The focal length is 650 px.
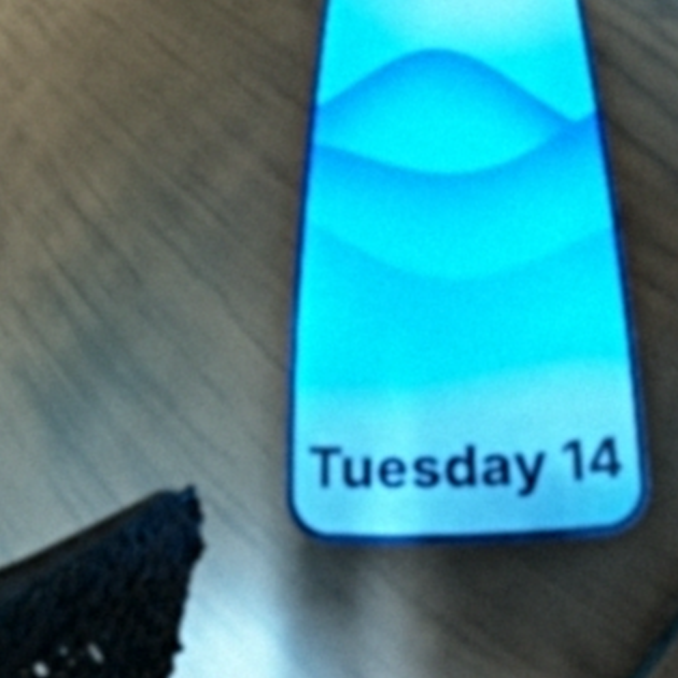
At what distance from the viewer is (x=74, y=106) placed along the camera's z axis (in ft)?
0.63

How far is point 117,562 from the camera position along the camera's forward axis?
0.08 metres

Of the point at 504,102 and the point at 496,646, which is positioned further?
the point at 504,102

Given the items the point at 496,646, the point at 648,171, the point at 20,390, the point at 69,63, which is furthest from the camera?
the point at 69,63

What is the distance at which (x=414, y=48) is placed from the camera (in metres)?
0.16

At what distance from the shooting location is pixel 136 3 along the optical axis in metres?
0.20

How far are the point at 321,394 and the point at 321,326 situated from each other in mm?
15

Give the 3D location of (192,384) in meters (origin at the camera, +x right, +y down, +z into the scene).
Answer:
(-0.036, 0.012, 0.156)

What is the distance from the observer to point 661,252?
0.458 ft

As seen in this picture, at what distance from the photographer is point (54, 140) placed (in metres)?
0.19

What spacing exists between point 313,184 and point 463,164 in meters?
0.04

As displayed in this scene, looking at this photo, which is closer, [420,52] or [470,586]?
[470,586]

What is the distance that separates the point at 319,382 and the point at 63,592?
0.08 meters

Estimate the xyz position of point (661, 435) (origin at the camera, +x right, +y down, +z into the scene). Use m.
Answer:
(0.069, 0.023, 0.129)

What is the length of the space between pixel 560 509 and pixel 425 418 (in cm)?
3.4

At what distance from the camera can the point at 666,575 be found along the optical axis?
0.396 ft

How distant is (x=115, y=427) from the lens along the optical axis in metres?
0.16
